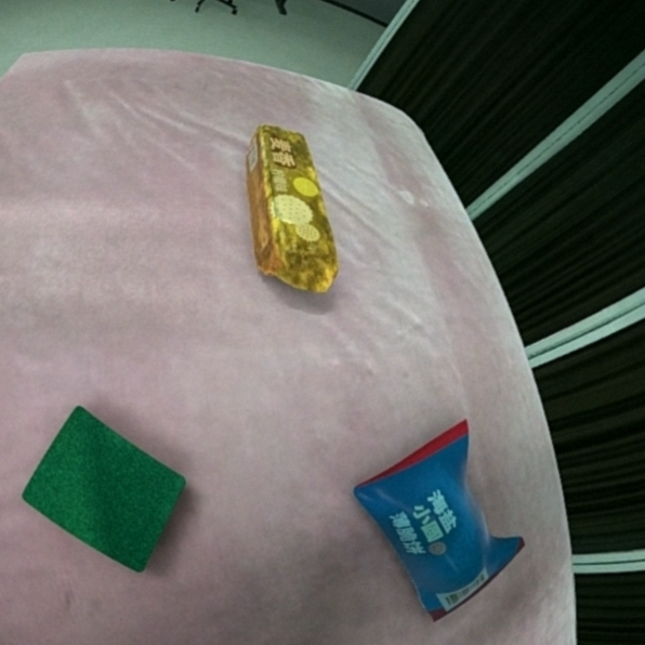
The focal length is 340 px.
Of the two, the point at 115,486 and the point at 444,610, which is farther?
the point at 444,610

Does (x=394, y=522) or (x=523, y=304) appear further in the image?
(x=523, y=304)

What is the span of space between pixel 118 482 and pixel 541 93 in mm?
1104

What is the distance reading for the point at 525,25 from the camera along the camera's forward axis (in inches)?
19.01

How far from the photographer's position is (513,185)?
0.93 m

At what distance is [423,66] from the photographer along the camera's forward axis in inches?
25.09

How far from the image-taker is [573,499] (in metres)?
0.61

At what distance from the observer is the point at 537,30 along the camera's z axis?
0.49m

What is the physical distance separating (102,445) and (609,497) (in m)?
0.93

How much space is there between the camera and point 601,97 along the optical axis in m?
0.59

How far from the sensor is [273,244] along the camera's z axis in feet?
0.83

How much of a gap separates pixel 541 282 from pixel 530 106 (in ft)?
1.63

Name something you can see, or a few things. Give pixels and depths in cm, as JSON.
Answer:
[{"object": "green sponge", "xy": [115, 522], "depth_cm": 14.3}, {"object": "blue snack bag", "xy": [422, 538], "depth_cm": 20.4}, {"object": "yellow biscuit package", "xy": [289, 251], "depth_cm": 25.2}]

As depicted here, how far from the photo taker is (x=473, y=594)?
0.673 feet

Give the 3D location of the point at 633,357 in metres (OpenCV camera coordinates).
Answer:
(0.697, 0.080, 0.547)

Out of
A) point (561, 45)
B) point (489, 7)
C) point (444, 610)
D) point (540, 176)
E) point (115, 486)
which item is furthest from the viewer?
point (540, 176)

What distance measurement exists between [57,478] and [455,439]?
11.86 inches

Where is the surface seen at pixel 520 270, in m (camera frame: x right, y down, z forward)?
(0.574, -0.152, 0.881)
